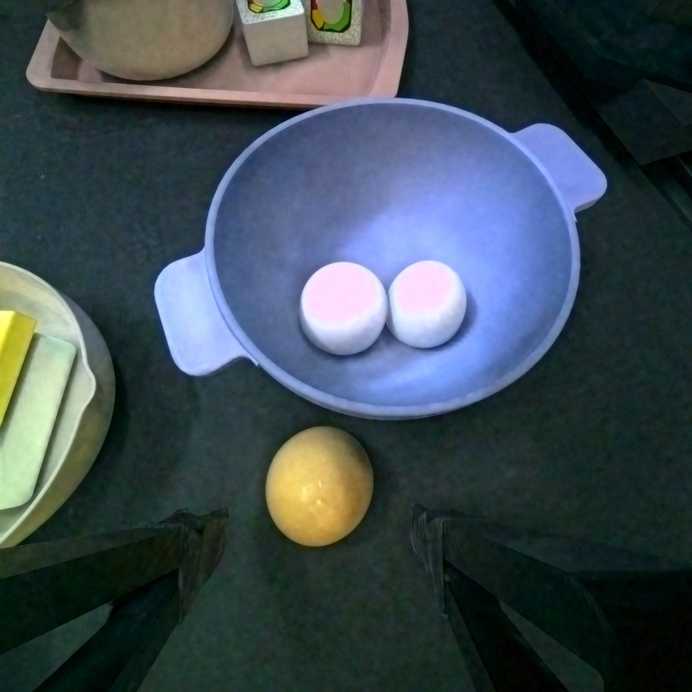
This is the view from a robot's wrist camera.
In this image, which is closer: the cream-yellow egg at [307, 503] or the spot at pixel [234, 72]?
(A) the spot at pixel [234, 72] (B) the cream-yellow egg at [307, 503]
B
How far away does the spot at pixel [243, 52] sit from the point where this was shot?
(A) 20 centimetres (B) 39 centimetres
A
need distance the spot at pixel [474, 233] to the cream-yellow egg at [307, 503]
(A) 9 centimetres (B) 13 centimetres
B
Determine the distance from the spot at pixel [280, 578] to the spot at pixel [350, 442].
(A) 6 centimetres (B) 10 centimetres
A
